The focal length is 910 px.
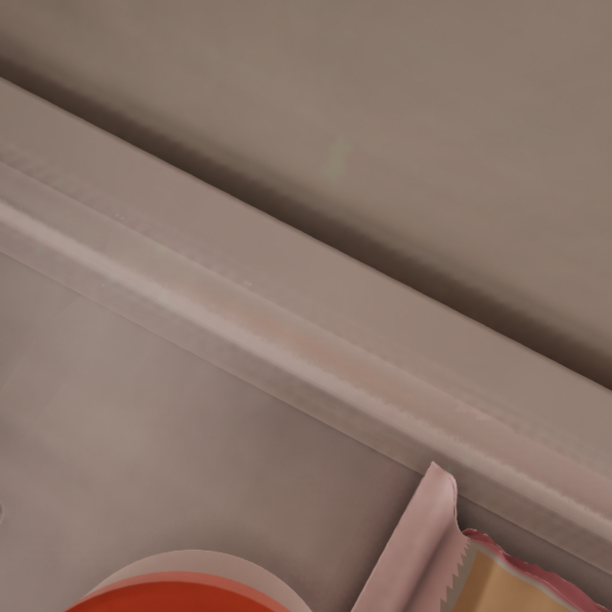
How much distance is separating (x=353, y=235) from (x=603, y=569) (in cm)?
11.2

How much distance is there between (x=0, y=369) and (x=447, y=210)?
5.15 inches

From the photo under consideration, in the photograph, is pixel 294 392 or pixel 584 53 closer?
pixel 584 53

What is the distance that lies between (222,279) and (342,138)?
0.047 metres

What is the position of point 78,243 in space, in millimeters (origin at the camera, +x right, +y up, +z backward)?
(-53, 15, -208)

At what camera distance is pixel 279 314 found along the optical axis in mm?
179

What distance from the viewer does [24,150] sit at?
17.2 cm

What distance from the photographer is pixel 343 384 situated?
0.209 metres

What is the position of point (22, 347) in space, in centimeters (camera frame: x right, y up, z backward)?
(-7.2, -1.1, -22.8)

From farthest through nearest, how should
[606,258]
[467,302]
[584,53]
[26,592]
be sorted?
[26,592] > [467,302] > [606,258] > [584,53]

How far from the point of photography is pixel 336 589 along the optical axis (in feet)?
0.733

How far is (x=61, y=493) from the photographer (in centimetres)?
22.2

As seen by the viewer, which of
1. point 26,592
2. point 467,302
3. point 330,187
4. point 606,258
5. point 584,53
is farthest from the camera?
point 26,592

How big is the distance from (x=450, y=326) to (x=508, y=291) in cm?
1.3

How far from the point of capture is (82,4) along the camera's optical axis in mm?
139

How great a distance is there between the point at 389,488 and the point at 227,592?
0.355ft

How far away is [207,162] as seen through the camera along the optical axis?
18.3 centimetres

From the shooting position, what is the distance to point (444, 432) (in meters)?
0.204

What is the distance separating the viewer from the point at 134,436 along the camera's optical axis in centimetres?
22.6

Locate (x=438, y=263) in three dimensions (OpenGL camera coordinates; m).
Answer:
(0.025, 0.008, -0.175)

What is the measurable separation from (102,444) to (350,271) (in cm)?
8.9

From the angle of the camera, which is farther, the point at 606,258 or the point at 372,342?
the point at 372,342
